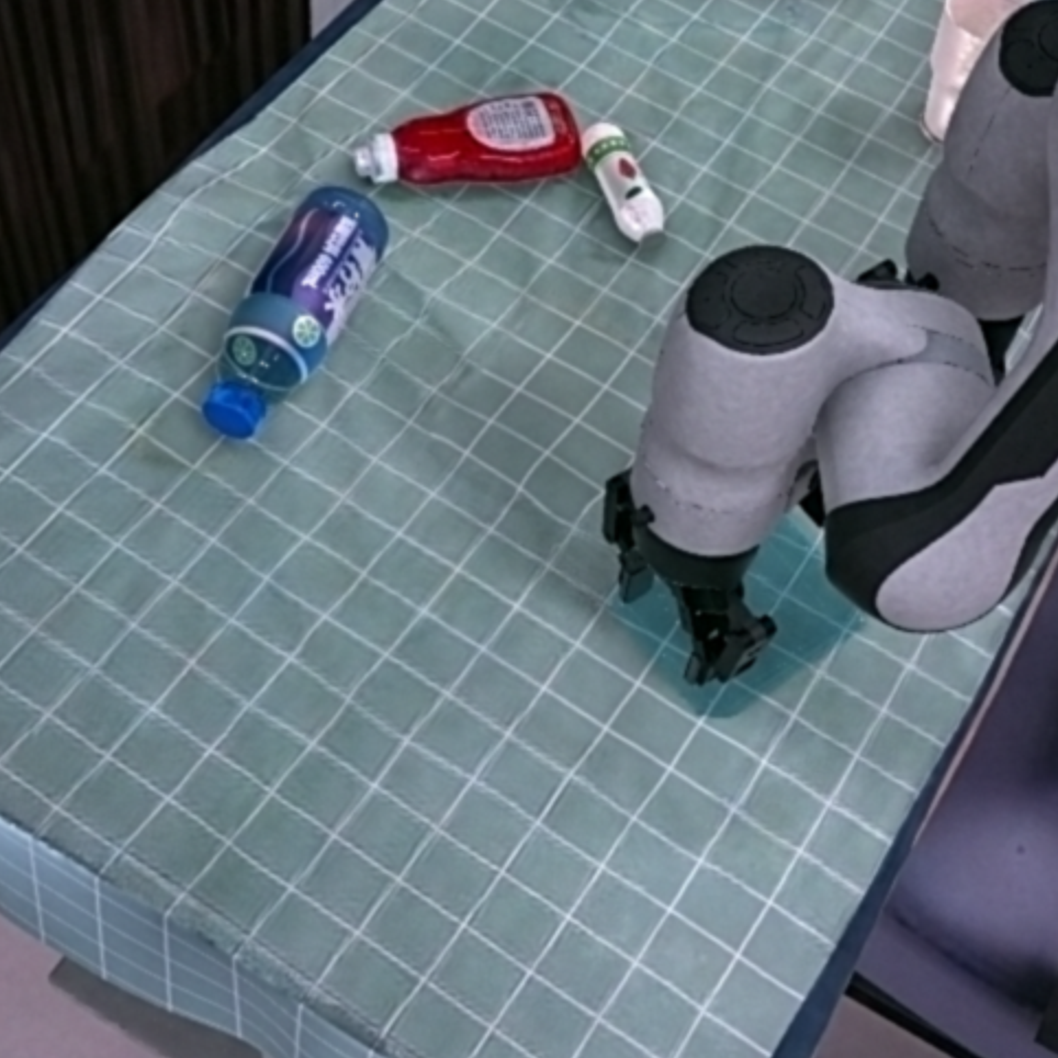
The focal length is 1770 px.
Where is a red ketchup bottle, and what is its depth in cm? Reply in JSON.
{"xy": [490, 141], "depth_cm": 136.5}
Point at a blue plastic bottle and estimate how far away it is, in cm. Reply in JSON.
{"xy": [317, 290], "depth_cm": 122.7}
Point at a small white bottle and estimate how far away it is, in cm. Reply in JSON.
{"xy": [606, 163], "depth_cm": 138.2}
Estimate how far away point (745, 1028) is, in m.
1.012
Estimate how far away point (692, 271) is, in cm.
136.4
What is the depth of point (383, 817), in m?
1.066
